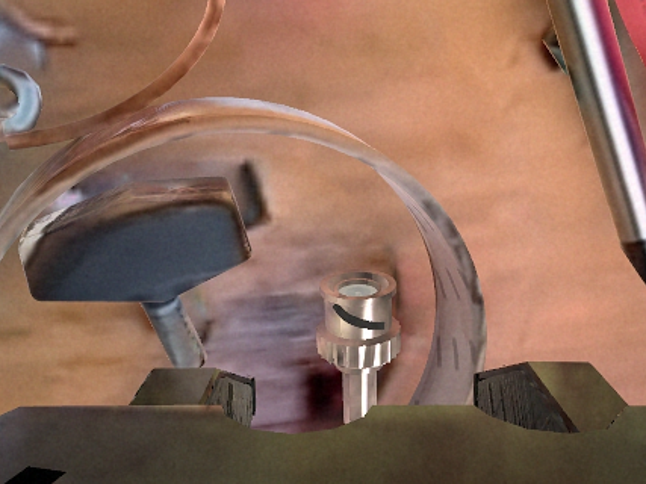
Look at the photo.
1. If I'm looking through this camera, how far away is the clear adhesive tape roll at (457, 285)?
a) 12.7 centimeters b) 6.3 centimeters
a) 12.7 centimeters
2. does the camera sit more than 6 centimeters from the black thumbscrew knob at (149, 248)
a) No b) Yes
b) Yes
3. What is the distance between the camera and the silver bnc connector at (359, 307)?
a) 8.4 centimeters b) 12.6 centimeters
b) 12.6 centimeters
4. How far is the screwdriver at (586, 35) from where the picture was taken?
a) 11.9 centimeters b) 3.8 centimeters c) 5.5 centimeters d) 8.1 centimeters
a) 11.9 centimeters
